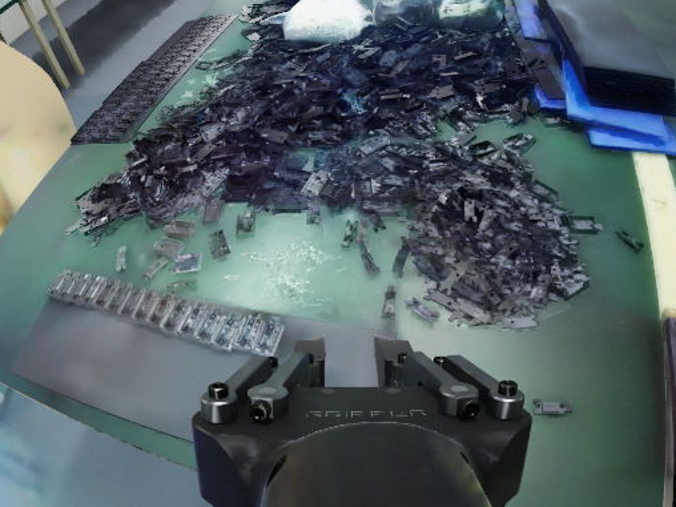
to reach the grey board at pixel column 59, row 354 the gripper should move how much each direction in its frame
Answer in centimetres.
28.5 centimetres left / 7.3 centimetres down / 17.4 centimetres forward
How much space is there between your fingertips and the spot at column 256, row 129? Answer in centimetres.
39.3 centimetres
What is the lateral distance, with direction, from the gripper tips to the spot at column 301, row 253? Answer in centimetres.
3.7 centimetres left
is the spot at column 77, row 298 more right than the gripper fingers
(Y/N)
N
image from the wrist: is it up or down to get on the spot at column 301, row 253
up
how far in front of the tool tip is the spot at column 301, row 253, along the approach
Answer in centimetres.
21.8 centimetres
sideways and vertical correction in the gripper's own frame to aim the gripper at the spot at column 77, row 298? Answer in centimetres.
27.7 centimetres left / 2.2 centimetres down
